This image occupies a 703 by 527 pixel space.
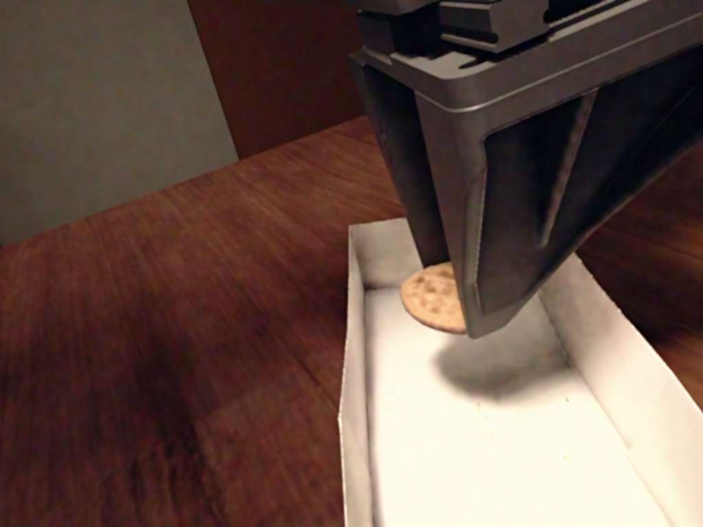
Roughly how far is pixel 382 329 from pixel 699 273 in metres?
0.177

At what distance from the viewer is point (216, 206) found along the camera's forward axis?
40.8cm

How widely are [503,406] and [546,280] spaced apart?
0.288ft

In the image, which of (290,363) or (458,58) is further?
(290,363)

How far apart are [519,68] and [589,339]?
15.0 cm

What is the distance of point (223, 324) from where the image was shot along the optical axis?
26.3 cm

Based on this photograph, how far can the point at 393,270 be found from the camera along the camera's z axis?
0.256 meters

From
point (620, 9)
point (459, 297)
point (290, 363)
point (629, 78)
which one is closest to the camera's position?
point (620, 9)

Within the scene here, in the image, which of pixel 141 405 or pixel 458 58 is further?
pixel 141 405

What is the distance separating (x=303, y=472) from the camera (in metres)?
0.176

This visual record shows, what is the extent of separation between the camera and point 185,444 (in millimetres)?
196

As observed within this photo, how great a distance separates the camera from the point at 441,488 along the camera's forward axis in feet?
0.527

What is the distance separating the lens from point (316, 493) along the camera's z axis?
168 mm

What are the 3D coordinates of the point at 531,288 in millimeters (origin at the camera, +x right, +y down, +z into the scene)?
(51, 7, 120)

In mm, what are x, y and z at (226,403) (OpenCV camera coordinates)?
(-63, 70, 212)

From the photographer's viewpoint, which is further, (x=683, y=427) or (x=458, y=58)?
(x=683, y=427)

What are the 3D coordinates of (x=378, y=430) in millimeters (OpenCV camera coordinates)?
(12, 73, 185)

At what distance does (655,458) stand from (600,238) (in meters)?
0.163

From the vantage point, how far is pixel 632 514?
0.144m

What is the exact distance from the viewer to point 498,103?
0.067 m

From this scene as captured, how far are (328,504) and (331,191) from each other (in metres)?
0.281

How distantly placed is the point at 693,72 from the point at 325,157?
0.399 meters

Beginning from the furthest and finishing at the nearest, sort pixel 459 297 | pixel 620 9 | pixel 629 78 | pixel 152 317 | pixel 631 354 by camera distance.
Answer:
pixel 152 317 → pixel 631 354 → pixel 459 297 → pixel 629 78 → pixel 620 9
